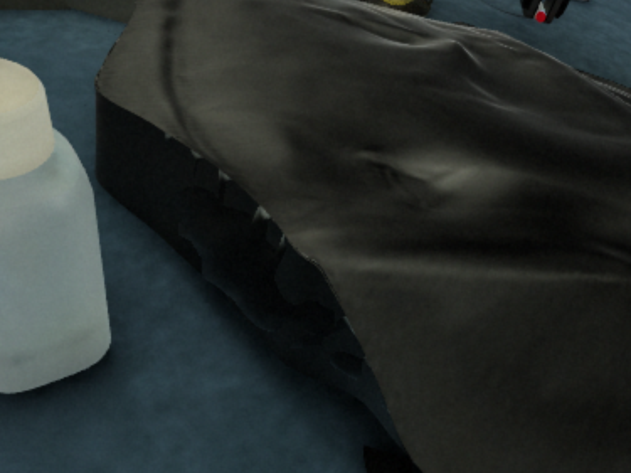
Taking depth into account, the white squeeze bottle seen at 51,276 and the point at 492,63 are 268 mm apart.
The picture puts the dark backpack seen at 572,354 at a depth of 194 mm.
The distance from the camera to the white squeeze bottle seen at 51,276 is 172 mm.
The point at 492,63 is at a depth of 331 mm.
The camera is separated from the point at 529,345 by 189 mm.
The depth offset of the point at 14,21 relative to the point at 604,271 is 182 mm.
In camera coordinates, the point at 349,297 has a depth of 173 mm.
